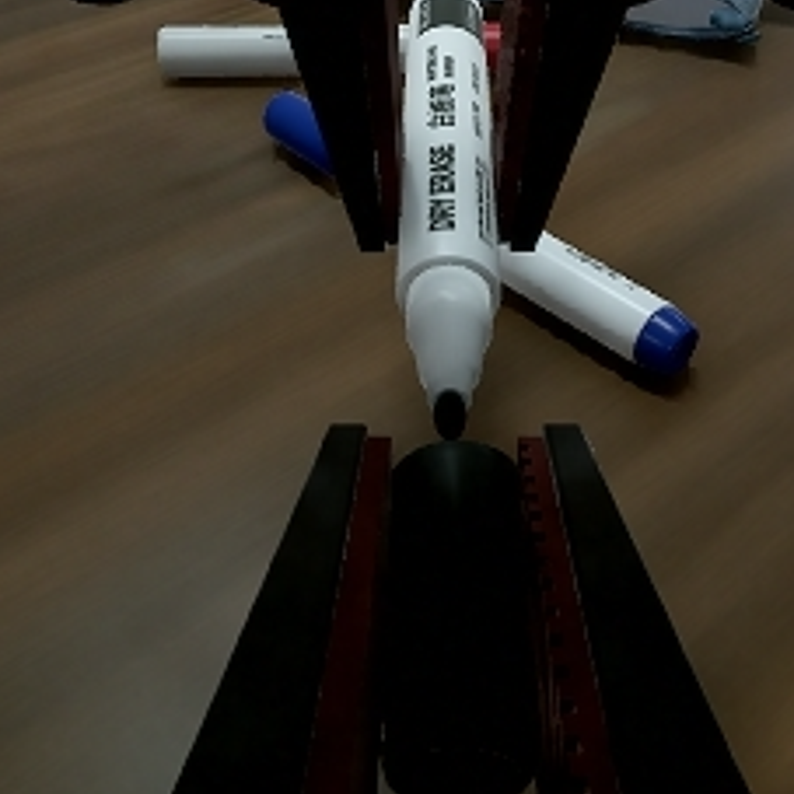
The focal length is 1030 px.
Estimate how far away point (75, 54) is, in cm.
36.4
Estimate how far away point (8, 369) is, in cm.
23.8
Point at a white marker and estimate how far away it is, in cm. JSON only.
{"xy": [456, 243], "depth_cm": 15.3}
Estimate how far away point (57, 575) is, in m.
0.194
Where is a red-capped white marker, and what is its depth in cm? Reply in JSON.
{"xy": [183, 61], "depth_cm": 33.9}
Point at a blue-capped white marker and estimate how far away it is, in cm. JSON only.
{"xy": [673, 341], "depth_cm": 22.5}
